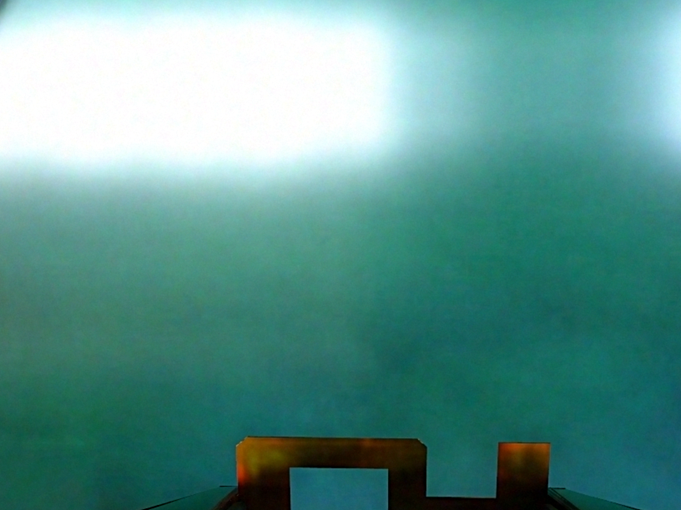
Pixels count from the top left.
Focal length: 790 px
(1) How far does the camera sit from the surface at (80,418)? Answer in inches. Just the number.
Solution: 5
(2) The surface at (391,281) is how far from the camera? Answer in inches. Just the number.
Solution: 5
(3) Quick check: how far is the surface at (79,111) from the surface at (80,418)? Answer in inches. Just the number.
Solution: 2
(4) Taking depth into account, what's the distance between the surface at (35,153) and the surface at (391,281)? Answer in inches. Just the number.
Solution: 2
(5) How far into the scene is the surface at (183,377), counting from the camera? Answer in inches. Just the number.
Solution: 5
